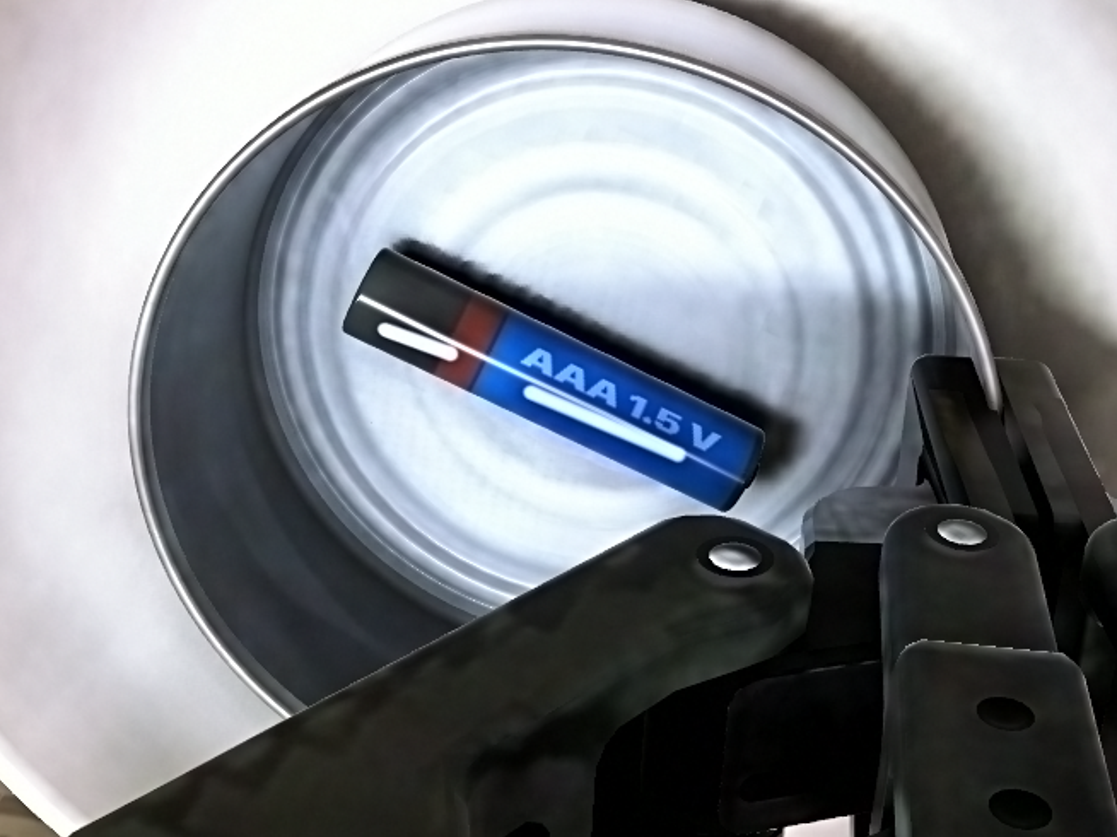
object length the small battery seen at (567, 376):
4.8 cm
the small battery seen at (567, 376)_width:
1.0 cm
